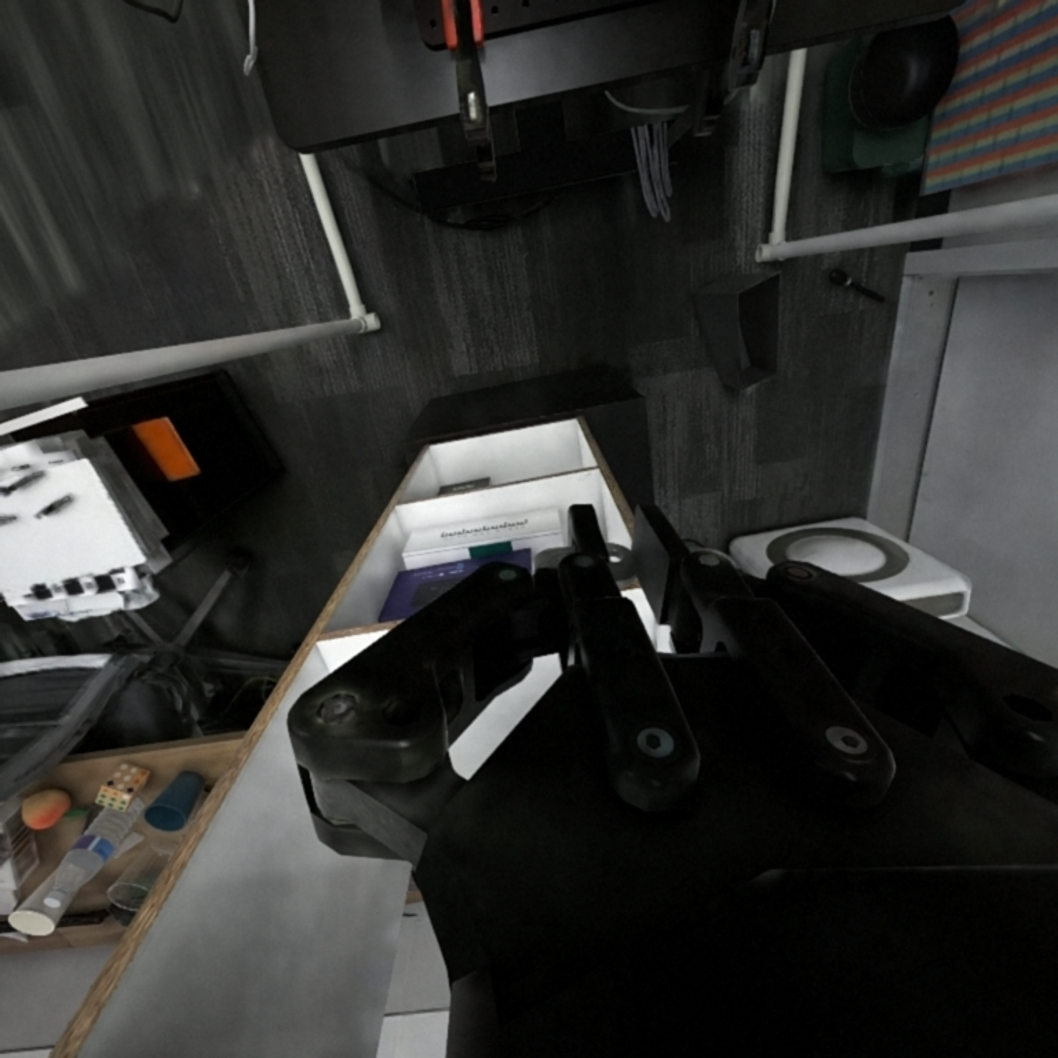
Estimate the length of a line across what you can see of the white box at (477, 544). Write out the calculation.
Actual size ≈ 20.9 cm
Edge pixels: (402, 556), (561, 531)
Size in pixels = √((561 - 402)² + (556 - 531)²) = 161 px
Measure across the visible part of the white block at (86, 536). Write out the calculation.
Actual size ≈ 35.2 cm
Edge pixels: (86, 435), (86, 619)
Size in pixels = 619 - 435 = 184 px
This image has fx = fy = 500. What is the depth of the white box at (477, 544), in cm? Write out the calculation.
Distance from the camera = focal length × actual size / size in pixels = 500 × 20.9 / 161 = 64.9 cm
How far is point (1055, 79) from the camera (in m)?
0.811
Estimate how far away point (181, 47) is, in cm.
109.3
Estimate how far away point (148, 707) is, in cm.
120.9
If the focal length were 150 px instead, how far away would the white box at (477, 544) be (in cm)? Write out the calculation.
Distance from the camera = focal length × actual size / size in pixels = 150 × 20.9 / 161 = 19.5 cm
